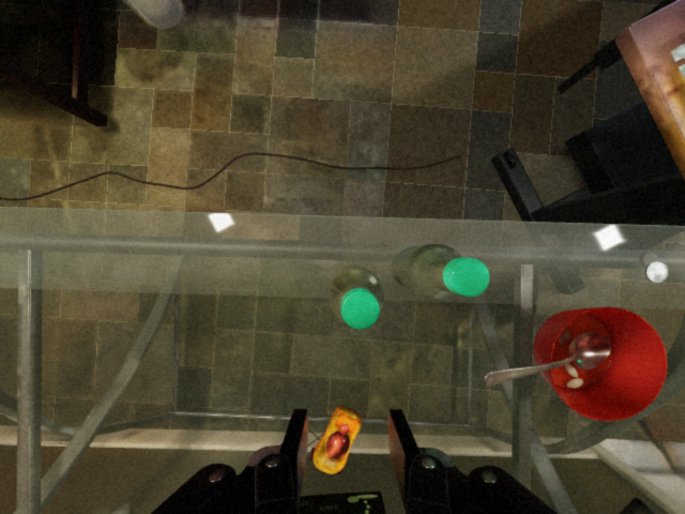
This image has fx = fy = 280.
the depth at the small yellow toy at (336, 458)? I need it in centimetres.
Roughly 32.2 cm.
What's the front-to-back distance from the bottle at (352, 292) to point (572, 333), relative to the camera? I need it in centimetres.
Roughly 15.8 cm.
Compute the depth of the silver spoon at (595, 352) in camera coordinates. I need it in centimetres.
Roughly 33.9 cm.
For this image, determine the depth of the red bowl at (634, 362). I need it in centimetres.
Roughly 31.9 cm.
From the bottle at (352, 292), how far is the silver spoon at (595, 352)? I need it in centimetres.
Roughly 34.6 cm.
